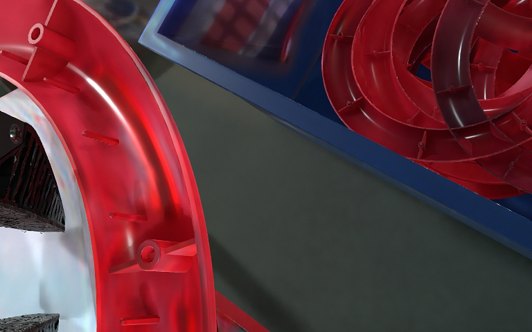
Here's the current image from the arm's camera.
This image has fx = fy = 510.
Query: Is the point at x=30, y=289 on the left or right of the gripper as seen in the photo?
Result: Left, I think.
Query: Tell me the sideways distance I'd have to cover to line up with the point at x=414, y=173.
Result: 19.8 cm right or so.
Query: What left-right shift would put the TCP in line with the point at x=522, y=218?
Result: My estimate is 27.8 cm right.
Query: How far must the end effector move forward until its tips are level with the point at x=30, y=289?
Result: Still 0.6 cm.
